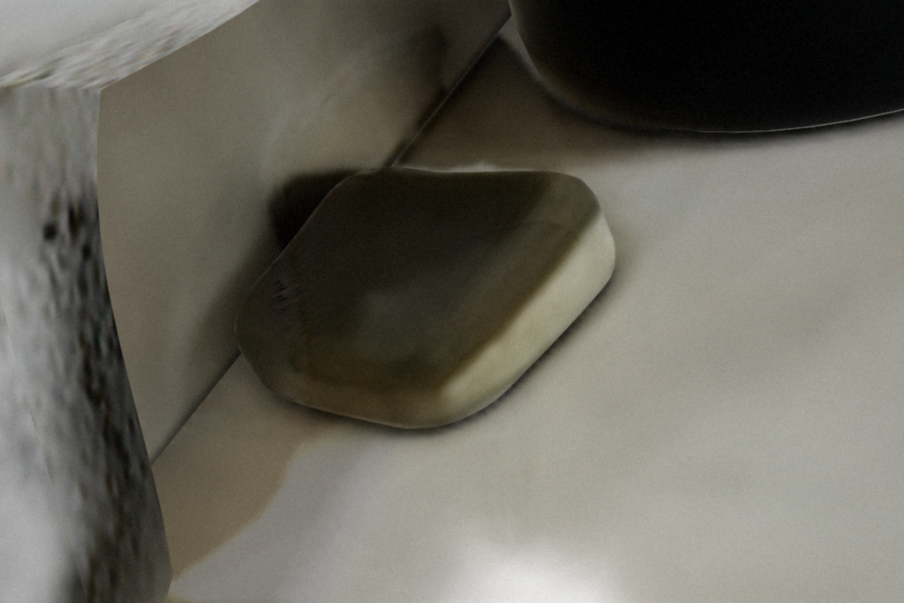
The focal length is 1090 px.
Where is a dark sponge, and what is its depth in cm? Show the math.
Pixel: (521, 255)
Edge pixels: (311, 407), (531, 170)
Size in pixels = √((531 − 311)² + (407 − 170)²) = 323 px
Physical size ≈ 6.3 cm
Distance = focal length × physical size / size in pixels = 1090 × 6.3 / 323 = 21.3 cm
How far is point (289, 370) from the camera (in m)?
0.21
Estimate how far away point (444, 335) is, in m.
0.19
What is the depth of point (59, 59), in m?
0.08
